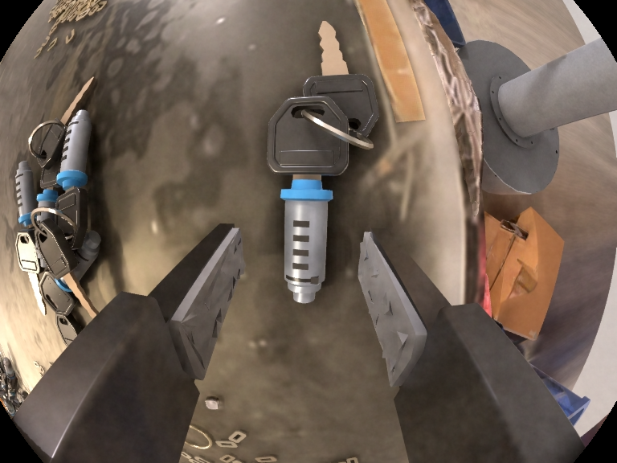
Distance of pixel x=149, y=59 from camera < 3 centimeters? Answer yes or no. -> No
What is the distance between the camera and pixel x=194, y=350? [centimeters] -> 3.4
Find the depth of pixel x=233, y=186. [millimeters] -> 78
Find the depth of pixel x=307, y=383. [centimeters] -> 8.6
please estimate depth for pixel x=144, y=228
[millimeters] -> 79
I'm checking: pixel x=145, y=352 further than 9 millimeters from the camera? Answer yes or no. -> Yes
